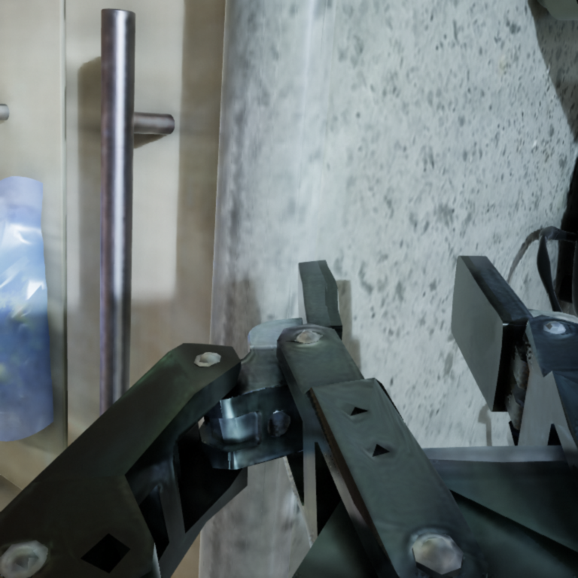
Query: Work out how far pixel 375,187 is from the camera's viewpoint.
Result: Pixel 375,187 sits about 236 mm away.
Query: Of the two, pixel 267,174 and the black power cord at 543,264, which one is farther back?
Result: The more distant is the black power cord at 543,264.
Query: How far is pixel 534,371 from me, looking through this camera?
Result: It's about 119 mm away.
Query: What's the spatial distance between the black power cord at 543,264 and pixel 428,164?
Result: Somewhere around 105 mm.
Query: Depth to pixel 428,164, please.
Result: Maybe 262 mm.
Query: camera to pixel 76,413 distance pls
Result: Close to 344 mm.
